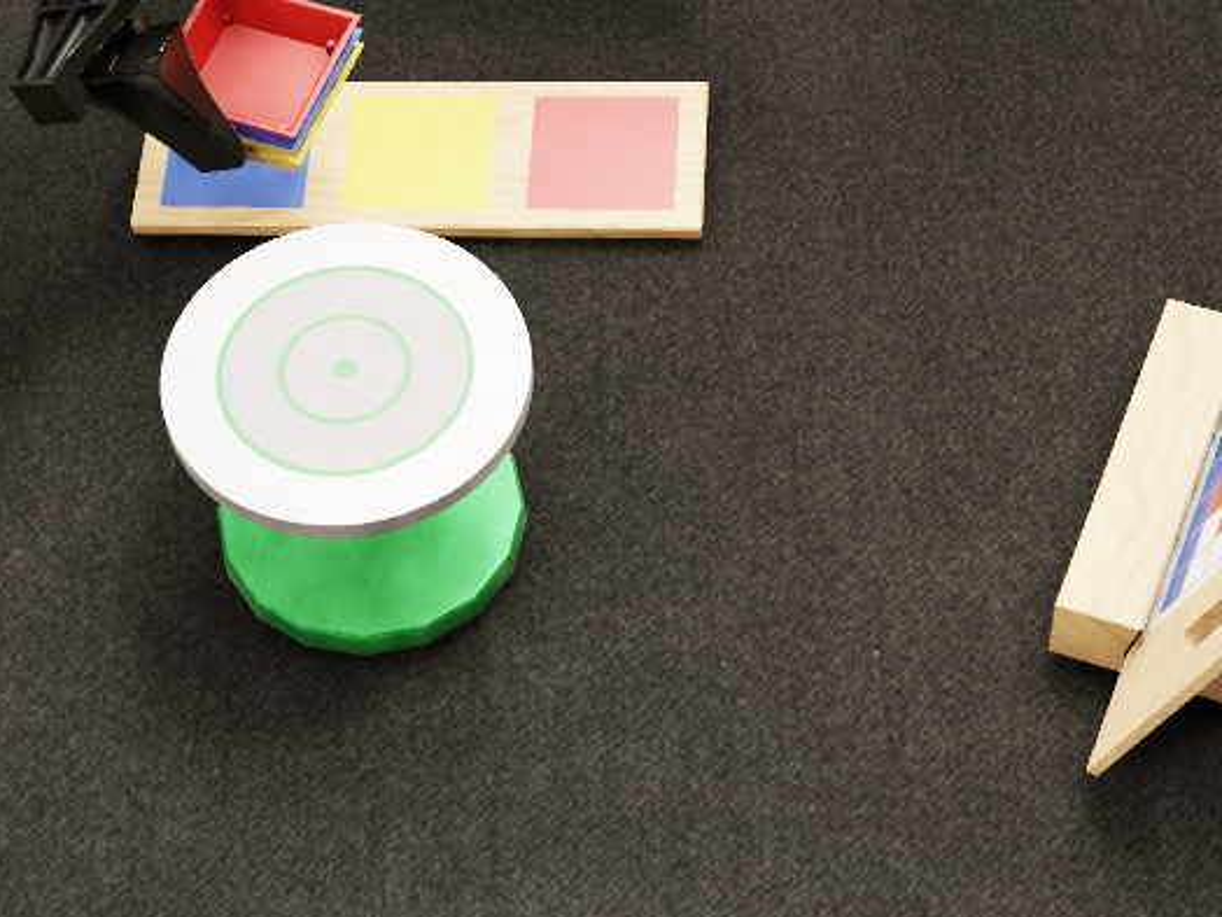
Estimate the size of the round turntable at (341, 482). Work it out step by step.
Real size ~ 14.3 cm
Edges: (334, 650), (354, 222)
Size in pixels = sqrt((354 - 334)**2 + (650 - 222)**2) = 428 px
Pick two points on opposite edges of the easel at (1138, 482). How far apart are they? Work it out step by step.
Real size ~ 2.8 cm
Edges: (1105, 471), (1189, 501)
Size in pixels = sqrt((1189 - 1105)**2 + (501 - 471)**2) = 89 px
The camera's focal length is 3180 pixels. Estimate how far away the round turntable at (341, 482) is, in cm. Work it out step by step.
Distance from the camera = focal length * real size / size in pixels = 3180 * 14.3 / 428 = 106.2 cm
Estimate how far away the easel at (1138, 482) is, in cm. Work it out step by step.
Distance from the camera = focal length * real size / size in pixels = 3180 * 2.8 / 89 = 100.0 cm
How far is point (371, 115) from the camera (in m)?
1.19
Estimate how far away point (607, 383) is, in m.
1.12
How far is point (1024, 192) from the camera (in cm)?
114.9
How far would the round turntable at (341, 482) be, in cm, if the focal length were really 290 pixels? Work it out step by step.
Distance from the camera = focal length * real size / size in pixels = 290 * 14.3 / 428 = 9.7 cm
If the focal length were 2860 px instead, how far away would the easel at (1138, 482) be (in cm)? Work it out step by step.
Distance from the camera = focal length * real size / size in pixels = 2860 * 2.8 / 89 = 90.0 cm
